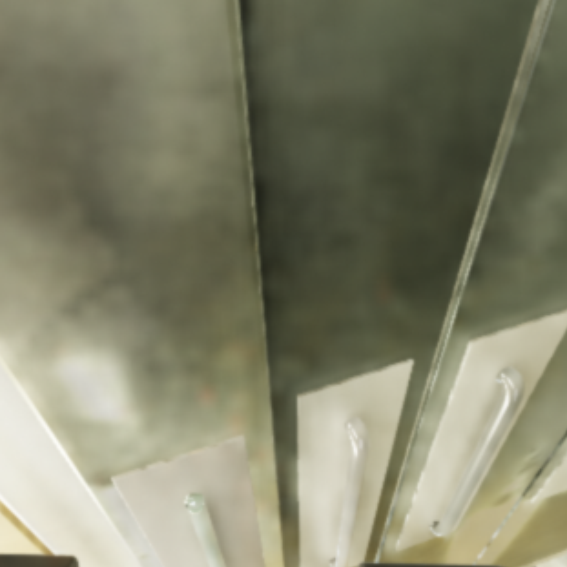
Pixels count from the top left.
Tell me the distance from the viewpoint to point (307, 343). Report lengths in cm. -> 15.6 cm
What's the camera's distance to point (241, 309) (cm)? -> 12.1 cm
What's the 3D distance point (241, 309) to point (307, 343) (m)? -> 0.044 m
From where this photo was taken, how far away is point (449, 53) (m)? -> 0.132 m
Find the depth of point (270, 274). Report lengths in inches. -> 5.3 in
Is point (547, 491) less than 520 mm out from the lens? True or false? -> True
